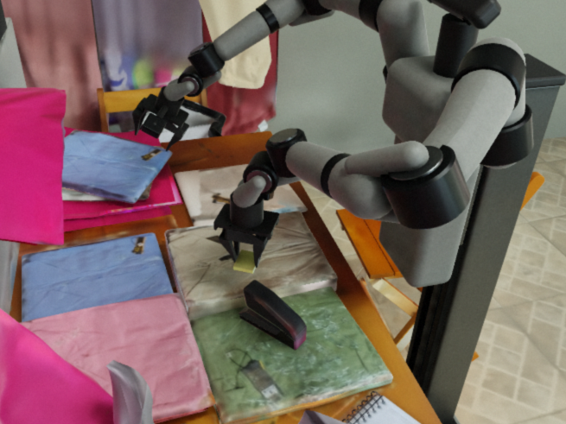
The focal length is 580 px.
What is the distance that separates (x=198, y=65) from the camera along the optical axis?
1.227 meters

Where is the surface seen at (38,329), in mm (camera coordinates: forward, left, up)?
(1008, 428, -205)

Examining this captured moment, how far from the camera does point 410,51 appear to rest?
3.427 feet

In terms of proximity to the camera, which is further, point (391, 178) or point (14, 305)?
point (14, 305)

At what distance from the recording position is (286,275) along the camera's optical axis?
3.796 feet

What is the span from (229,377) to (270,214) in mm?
284

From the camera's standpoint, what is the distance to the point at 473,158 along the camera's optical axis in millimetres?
678

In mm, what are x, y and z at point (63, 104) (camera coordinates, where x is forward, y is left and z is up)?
(1116, 429, 211)

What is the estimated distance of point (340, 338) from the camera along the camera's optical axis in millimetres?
1062

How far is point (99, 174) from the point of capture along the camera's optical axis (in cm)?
143.2

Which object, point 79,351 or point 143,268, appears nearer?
point 79,351

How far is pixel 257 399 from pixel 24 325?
431 mm

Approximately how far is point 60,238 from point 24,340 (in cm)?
25.6

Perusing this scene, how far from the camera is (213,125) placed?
1.905 m

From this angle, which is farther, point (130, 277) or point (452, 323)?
point (452, 323)

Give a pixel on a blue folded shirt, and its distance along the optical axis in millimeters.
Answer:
(113,170), 1451 millimeters

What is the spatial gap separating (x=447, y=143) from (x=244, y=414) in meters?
0.536

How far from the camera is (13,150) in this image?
3.072 feet
